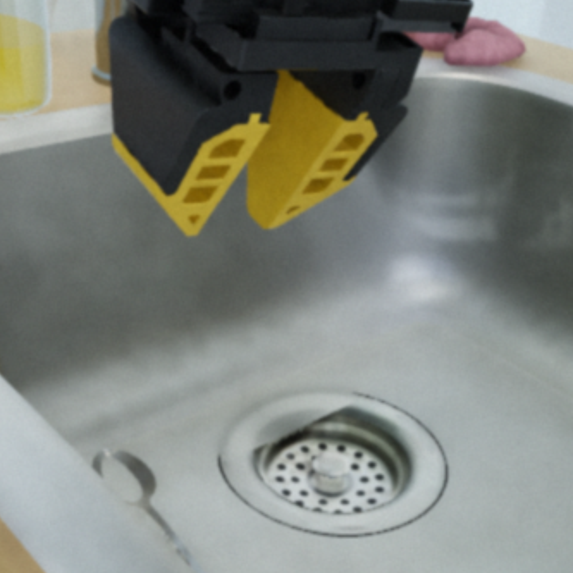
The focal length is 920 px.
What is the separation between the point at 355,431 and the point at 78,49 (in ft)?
0.93

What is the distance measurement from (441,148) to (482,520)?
0.25 meters

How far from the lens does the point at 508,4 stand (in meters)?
1.01

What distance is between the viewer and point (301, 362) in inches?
22.04

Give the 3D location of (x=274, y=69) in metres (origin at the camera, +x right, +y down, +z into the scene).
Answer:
(-0.003, -0.060, 0.261)

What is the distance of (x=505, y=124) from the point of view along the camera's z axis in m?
0.58

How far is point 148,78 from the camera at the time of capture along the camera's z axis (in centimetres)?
28.2

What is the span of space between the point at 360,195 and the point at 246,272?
0.315 feet

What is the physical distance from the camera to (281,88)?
1.051 feet

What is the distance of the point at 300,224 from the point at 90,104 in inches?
5.79

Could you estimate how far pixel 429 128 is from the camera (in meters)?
0.59

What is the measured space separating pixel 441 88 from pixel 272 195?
0.28m

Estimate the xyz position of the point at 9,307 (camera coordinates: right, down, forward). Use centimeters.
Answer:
(-13.4, 1.0, 44.6)

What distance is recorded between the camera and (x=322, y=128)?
1.002 ft

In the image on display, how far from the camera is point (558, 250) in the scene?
1.883ft

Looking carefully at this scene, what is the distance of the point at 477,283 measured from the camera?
24.54 inches

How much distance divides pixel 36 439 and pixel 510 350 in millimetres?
410

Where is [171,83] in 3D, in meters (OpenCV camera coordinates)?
(-0.034, -0.059, 0.274)
